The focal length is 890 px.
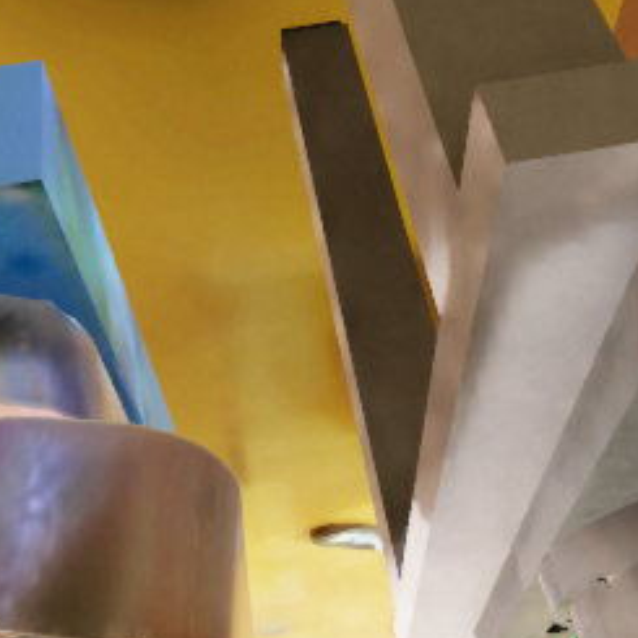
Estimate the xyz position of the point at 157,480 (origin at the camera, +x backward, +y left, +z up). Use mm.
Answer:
(-95, 18, -18)

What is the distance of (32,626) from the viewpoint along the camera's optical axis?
0.08m

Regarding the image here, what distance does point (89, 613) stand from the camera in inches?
3.32

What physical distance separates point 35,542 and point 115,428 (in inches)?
0.60

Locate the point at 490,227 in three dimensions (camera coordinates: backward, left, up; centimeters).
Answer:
(-10.3, -1.9, 1.0)

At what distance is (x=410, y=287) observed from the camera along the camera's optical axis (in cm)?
53.6

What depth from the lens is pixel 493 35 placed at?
0.23 m

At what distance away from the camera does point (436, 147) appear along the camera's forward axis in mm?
221

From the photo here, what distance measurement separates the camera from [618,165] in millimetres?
97

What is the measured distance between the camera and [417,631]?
24.8 cm

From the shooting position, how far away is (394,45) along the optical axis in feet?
0.82

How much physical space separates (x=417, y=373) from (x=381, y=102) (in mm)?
241

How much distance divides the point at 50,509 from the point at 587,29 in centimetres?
19.7

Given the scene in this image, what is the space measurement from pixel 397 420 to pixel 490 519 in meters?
0.30

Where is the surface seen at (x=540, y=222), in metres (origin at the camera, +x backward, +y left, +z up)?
(-0.103, -0.025, 0.011)

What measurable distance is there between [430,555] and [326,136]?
0.45m

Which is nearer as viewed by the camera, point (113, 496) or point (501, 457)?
point (113, 496)

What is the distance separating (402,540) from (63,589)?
37.9cm

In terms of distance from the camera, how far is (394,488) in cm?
46.4
